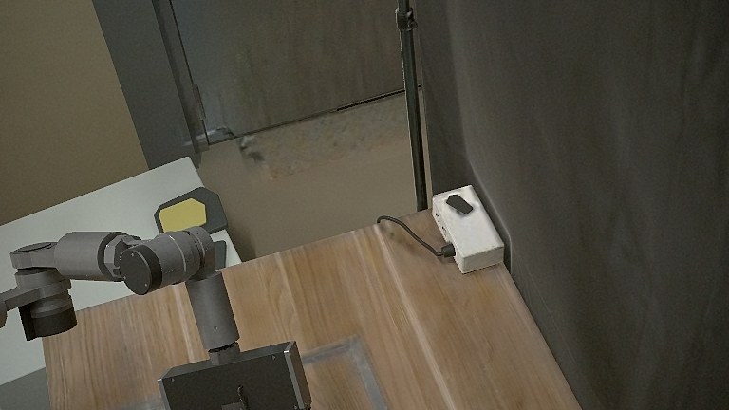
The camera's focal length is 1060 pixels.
Operator: What's the distance from my viewpoint to the white box @ [460, 206]?
a: 172 centimeters
b: 281 centimeters
Robot: a
Operator: How far into the scene is point [581, 23], counting from the camera?
a: 47 centimeters
b: 73 centimeters
c: 113 centimeters
Robot: c
Operator: Guess how far point [512, 327] is from the lens.
a: 291 centimeters
b: 90 centimeters
c: 162 centimeters
Robot: c
Operator: distance camera point [226, 120]
a: 870 centimeters
b: 313 centimeters
c: 522 centimeters
Robot: b
Operator: Measure how far point [226, 120] and the white box @ [460, 206] are from each other.
a: 95 centimeters
b: 154 centimeters
Robot: b
